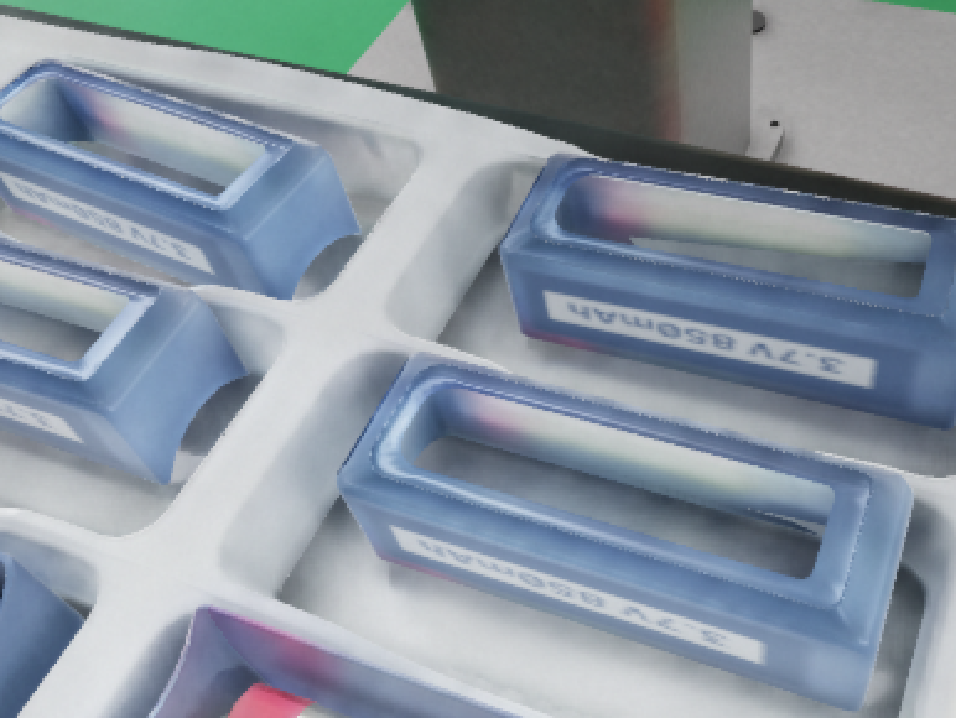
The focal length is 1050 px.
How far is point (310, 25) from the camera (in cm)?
159.4
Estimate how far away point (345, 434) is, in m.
0.176
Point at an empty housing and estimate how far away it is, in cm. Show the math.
Pixel: (424, 523)
Endpoints: (347, 456), (891, 596)
Apparent size = sqrt((891 - 347)^2 + (596 - 456)^2) = 562 px
Physical size: about 7.8 cm
Distance = focal length * physical size / apparent size = 1050 * 7.8 / 562 = 14.6 cm
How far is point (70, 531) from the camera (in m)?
0.157
